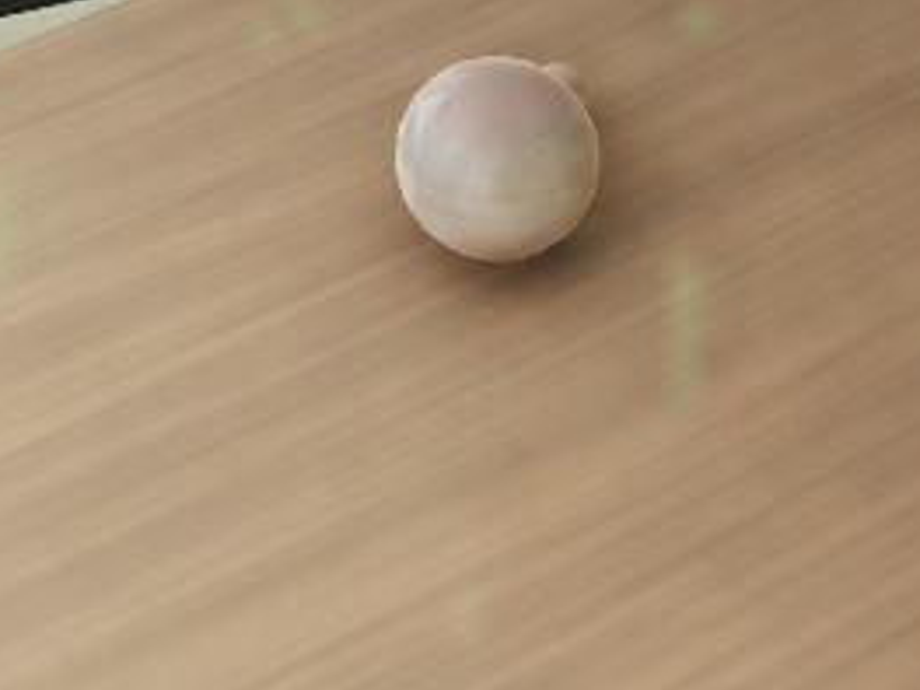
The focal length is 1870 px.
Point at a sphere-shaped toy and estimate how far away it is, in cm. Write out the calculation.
Position in the image: (501, 173)
Edges: (395, 159), (597, 159)
Apparent span = 597 − 395 = 202 px
Real span ≈ 3.4 cm
Distance = focal length × real span / apparent span = 1870 × 3.4 / 202 = 31.5 cm
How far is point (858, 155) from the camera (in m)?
0.346
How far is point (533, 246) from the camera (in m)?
0.320
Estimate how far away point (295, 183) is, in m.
0.355
